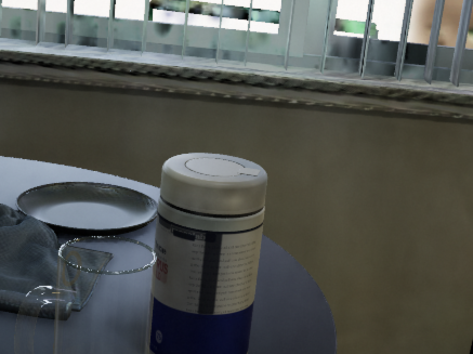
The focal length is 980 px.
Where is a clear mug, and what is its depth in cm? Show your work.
Location: (89, 274)
Opposite edges: (17, 318), (151, 326)
Apparent span = √((151 - 17)² + (326 - 318)²) = 134 px
True span ≈ 12.2 cm
Depth = focal length × true span / apparent span = 980 × 12.2 / 134 = 89.2 cm
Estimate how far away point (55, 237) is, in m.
1.27
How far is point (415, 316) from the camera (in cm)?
212.4
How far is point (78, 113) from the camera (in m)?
1.90
